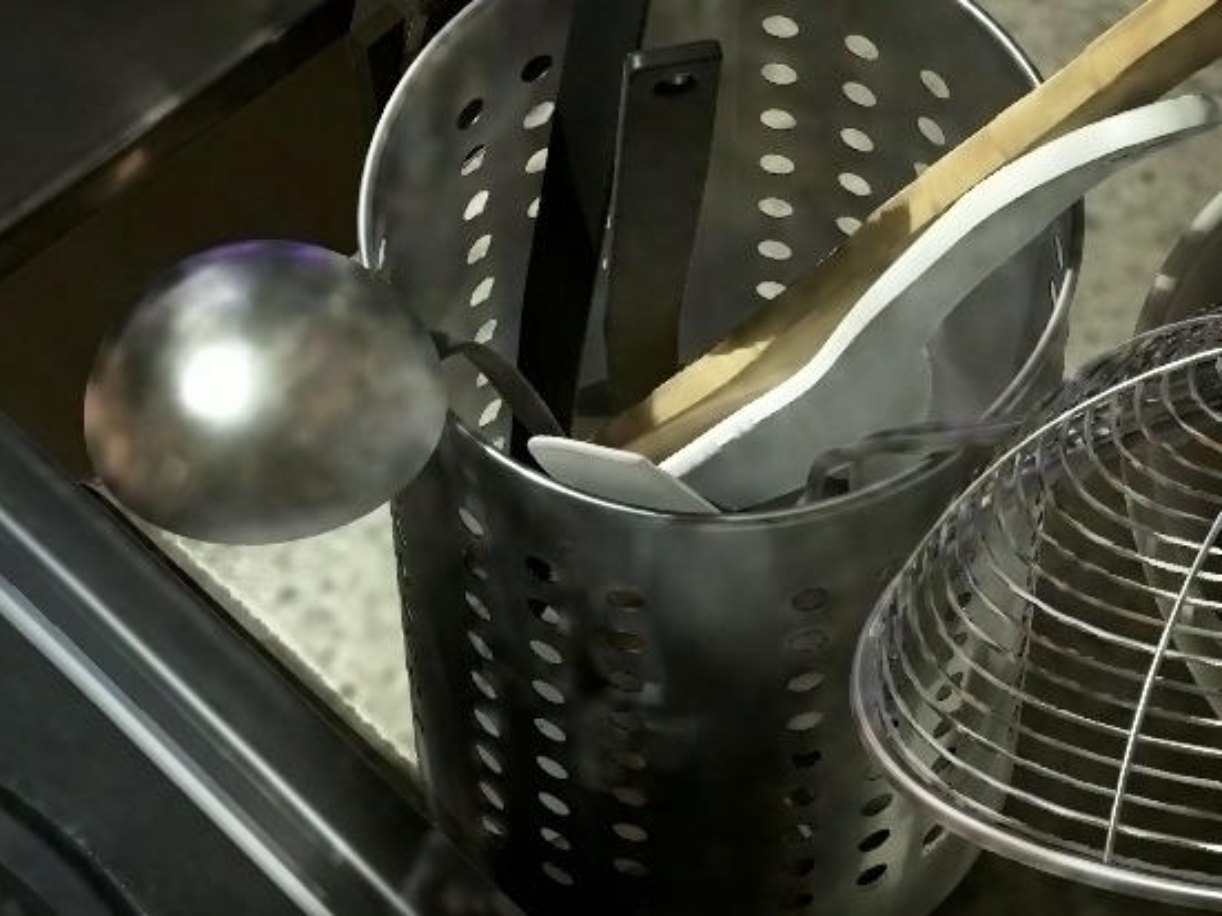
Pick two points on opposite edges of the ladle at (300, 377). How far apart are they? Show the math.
True size ≈ 4.9 cm
Edge pixels: (247, 242), (356, 520)
Apparent size = √((356 - 247)² + (520 - 242)²) = 299 px
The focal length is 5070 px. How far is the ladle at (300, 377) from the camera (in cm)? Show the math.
Distance = focal length × true size / apparent size = 5070 × 4.9 / 299 = 83.1 cm
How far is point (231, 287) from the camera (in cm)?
78.7
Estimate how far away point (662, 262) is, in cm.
86.4
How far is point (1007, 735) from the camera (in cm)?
93.8
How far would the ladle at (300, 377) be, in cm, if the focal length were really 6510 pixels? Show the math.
Distance = focal length × true size / apparent size = 6510 × 4.9 / 299 = 106.7 cm
